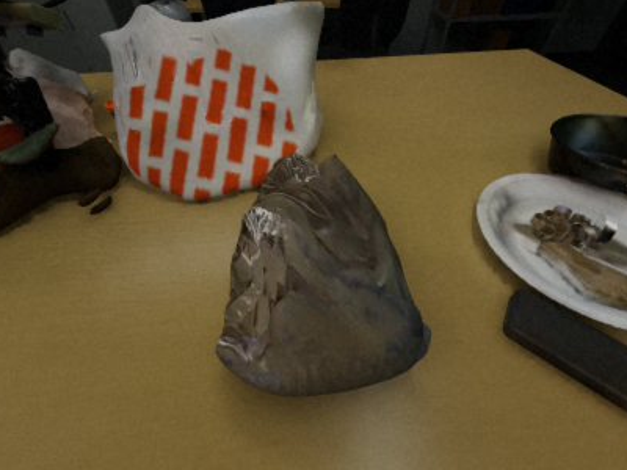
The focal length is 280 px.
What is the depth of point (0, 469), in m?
0.211
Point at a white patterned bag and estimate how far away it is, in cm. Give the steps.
Position in the image: (218, 102)
Edges: (114, 103), (317, 99)
Size in the image = sqrt((317 - 114)**2 + (103 - 99)**2) = 203 px
Physical size ~ 30.5 cm
Depth = focal length * physical size / size in the image = 280 * 30.5 / 203 = 42.1 cm
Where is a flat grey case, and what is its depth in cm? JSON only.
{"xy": [598, 350], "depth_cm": 24.5}
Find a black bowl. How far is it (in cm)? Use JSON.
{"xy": [610, 160], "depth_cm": 45.3}
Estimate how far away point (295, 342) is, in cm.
20.0
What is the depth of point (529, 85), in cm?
66.5
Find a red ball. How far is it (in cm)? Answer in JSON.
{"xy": [11, 140], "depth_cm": 39.1}
